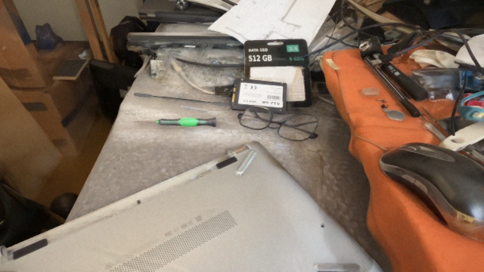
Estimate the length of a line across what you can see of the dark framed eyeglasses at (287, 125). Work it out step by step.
Actual size ≈ 13.1 cm
Edge pixels: (237, 116), (315, 130)
Size in the image = √((315 - 237)² + (130 - 116)²) = 79 px
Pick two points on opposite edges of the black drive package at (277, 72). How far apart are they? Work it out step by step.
Actual size ≈ 13.0 cm
Edge pixels: (242, 74), (309, 71)
Size in the image = √((309 - 242)² + (74 - 71)²) = 67 px
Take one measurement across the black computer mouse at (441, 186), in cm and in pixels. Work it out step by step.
Actual size ≈ 5.4 cm
Edge pixels: (425, 207), (466, 156)
Size in the image = √((466 - 425)² + (207 - 156)²) = 65 px
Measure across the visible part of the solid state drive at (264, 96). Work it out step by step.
Actual size ≈ 9.8 cm
Edge pixels: (233, 93), (286, 99)
Size in the image = √((286 - 233)² + (99 - 93)²) = 53 px
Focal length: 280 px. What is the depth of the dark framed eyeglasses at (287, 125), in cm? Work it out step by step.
Distance = focal length · actual size / size in the image = 280 · 13.1 / 79 = 46.4 cm
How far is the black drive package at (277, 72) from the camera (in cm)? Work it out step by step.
Distance = focal length · actual size / size in the image = 280 · 13.0 / 67 = 54.3 cm
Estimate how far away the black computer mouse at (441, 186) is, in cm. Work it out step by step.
Distance = focal length · actual size / size in the image = 280 · 5.4 / 65 = 23.3 cm
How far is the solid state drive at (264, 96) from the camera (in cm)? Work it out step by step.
Distance = focal length · actual size / size in the image = 280 · 9.8 / 53 = 51.8 cm
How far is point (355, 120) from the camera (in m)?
0.337
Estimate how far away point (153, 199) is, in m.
0.337
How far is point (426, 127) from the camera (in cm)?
31.4
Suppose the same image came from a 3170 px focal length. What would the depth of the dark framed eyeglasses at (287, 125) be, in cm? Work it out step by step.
Distance = focal length · actual size / size in the image = 3170 · 13.1 / 79 = 525.7 cm
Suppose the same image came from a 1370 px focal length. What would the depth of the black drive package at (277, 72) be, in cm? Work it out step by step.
Distance = focal length · actual size / size in the image = 1370 · 13.0 / 67 = 265.8 cm
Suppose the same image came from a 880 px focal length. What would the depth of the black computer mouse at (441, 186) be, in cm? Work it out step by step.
Distance = focal length · actual size / size in the image = 880 · 5.4 / 65 = 73.1 cm
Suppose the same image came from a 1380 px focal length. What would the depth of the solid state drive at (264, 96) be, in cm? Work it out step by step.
Distance = focal length · actual size / size in the image = 1380 · 9.8 / 53 = 255.2 cm
